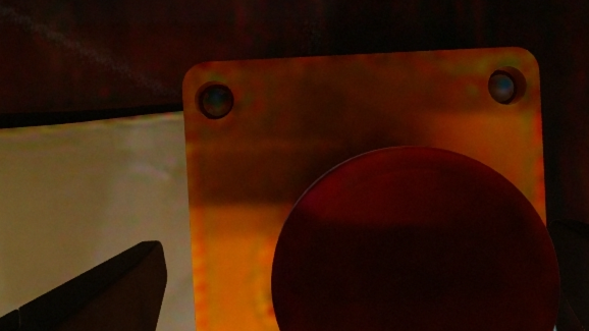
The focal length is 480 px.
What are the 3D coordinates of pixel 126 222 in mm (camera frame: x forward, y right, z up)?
(185, -64, -22)

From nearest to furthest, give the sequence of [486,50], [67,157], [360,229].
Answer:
[360,229]
[486,50]
[67,157]

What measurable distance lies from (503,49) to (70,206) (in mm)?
160

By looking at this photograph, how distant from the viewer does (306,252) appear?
61 millimetres

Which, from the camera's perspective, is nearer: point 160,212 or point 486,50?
point 486,50

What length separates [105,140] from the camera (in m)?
0.184

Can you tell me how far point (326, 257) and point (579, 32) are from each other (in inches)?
7.09

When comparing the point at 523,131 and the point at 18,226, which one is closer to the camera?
the point at 523,131

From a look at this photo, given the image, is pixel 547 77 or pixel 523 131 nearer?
pixel 523 131

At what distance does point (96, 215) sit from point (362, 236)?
15.0 centimetres

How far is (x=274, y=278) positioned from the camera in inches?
2.48

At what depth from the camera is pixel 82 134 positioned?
0.183 meters

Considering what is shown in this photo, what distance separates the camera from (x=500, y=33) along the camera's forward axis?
0.189 metres

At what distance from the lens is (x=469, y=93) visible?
9.5 cm

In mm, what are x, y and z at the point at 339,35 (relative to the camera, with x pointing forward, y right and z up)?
(189, 18, 51)

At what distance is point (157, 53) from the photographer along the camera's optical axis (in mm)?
189

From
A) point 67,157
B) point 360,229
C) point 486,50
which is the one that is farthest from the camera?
point 67,157

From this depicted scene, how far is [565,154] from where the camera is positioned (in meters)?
0.189

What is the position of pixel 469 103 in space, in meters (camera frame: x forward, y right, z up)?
(0.095, 0.035, 0.012)

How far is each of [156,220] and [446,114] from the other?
126mm

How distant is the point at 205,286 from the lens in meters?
0.095

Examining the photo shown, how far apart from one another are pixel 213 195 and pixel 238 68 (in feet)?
0.083

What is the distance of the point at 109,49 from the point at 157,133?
0.039 metres
